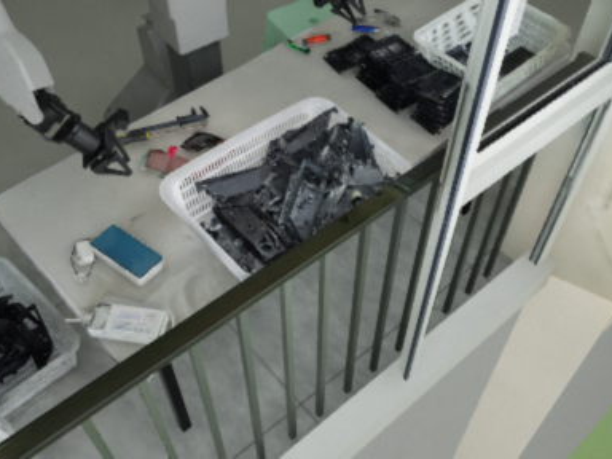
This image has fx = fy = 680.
the white plastic basket @ column 321, row 105 distance to camera: 5.5 feet.
the white plastic basket @ column 321, row 105 / the surface at column 407, row 85 distance: 0.9 feet.
point-to-point distance the surface at column 2, row 372–the surface at column 311, row 200: 4.0 feet.
